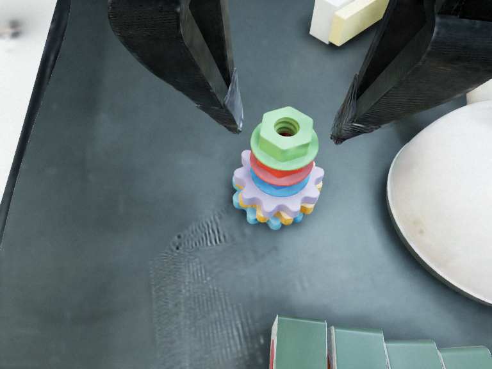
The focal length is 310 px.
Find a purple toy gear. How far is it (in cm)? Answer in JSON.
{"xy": [269, 202], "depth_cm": 17.0}
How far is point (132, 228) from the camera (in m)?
0.194
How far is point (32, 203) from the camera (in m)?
0.203
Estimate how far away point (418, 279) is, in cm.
17.6
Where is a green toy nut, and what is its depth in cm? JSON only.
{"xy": [273, 145], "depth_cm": 14.2}
